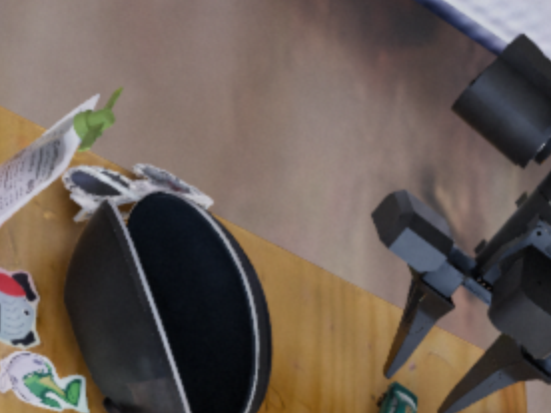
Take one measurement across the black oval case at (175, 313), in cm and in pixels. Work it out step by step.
Real span ≈ 11.6 cm
Edges: (78, 346), (261, 285)
Span in pixels = √((261 − 78)² + (346 − 285)²) = 193 px
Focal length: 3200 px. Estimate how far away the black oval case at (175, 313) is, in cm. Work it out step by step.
Depth = focal length × real span ÷ span in pixels = 3200 × 11.6 ÷ 193 = 192.3 cm
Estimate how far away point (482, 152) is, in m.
4.02
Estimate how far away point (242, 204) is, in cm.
367.4
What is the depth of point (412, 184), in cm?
389.4
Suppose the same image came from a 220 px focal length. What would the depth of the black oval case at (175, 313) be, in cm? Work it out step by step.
Depth = focal length × real span ÷ span in pixels = 220 × 11.6 ÷ 193 = 13.2 cm
